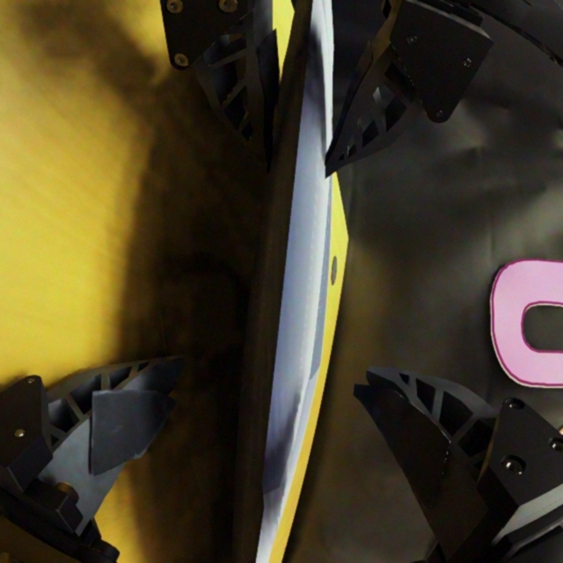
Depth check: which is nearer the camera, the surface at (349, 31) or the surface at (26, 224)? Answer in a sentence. The nearer to the camera, of the surface at (349, 31) and the surface at (26, 224), is the surface at (26, 224).
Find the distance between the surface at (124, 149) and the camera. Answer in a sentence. The surface at (124, 149) lies at roughly 9.1 cm from the camera.
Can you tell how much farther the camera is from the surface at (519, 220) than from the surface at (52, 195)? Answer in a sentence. Behind the surface at (52, 195), at a greater camera distance, sits the surface at (519, 220), by 45.6 cm.
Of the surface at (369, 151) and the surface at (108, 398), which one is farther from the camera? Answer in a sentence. Checking the surface at (108, 398) against the surface at (369, 151), the farther from the camera turns out to be the surface at (369, 151).
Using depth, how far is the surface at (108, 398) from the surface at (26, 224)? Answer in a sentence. The surface at (108, 398) and the surface at (26, 224) are 5.5 cm apart.
